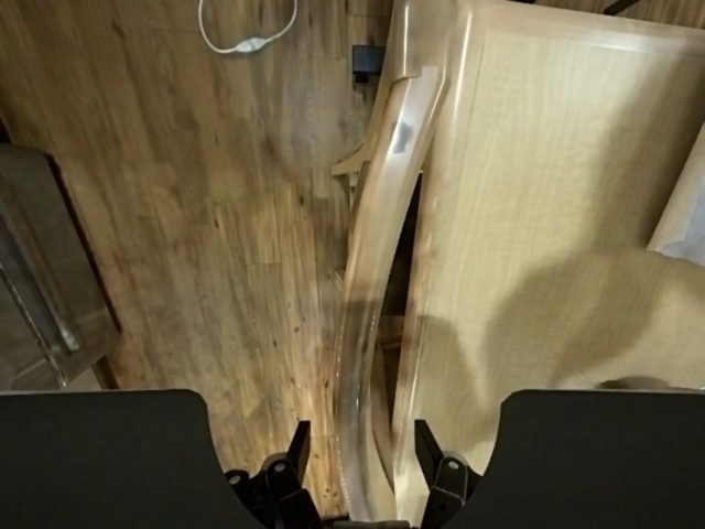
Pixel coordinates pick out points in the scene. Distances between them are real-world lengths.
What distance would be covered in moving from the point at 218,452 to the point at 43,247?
4.242 feet

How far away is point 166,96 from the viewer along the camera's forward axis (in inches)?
30.87

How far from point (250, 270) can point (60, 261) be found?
1.946 ft

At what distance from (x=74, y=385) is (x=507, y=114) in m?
1.497

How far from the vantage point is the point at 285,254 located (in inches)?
39.67

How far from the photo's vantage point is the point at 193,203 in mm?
899

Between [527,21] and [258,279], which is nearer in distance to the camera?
[527,21]

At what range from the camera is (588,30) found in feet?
0.630

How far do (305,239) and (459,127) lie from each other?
847 mm

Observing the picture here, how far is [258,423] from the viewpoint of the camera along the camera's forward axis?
129.8 cm

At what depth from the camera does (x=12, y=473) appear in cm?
1.2

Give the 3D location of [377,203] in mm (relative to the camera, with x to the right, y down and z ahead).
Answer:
(12, -29, 111)

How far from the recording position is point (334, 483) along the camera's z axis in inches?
60.81

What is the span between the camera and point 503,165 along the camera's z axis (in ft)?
0.721

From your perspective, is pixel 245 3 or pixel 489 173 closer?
pixel 489 173

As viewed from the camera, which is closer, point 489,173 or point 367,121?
point 489,173

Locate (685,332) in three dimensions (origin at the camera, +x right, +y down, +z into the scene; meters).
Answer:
(0.465, 0.095, 0.324)
